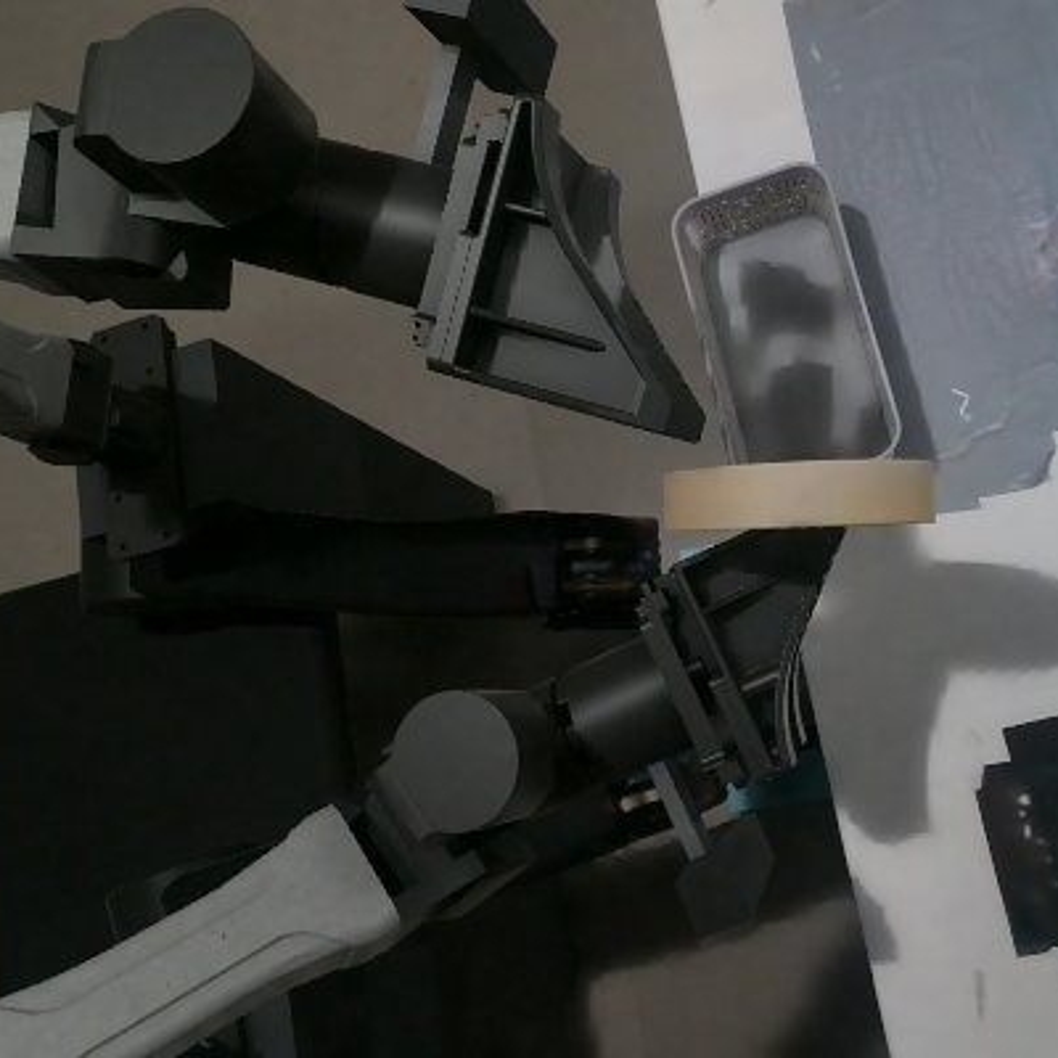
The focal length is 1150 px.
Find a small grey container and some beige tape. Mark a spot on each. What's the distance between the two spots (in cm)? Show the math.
Small grey container: at (784, 310), depth ~ 70.2 cm
Beige tape: at (755, 501), depth ~ 42.8 cm
Offset in the image plane ~ 13.3 cm
Depth offset = 70.2 - 42.8 = 27.4 cm
Distance = sqrt(offset in the image plane**2 + depth offset**2) = sqrt(13.3**2 + 27.4**2) = 30.5 cm
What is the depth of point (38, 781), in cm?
113.3
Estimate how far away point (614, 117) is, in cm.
160.9
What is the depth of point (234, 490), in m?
0.93
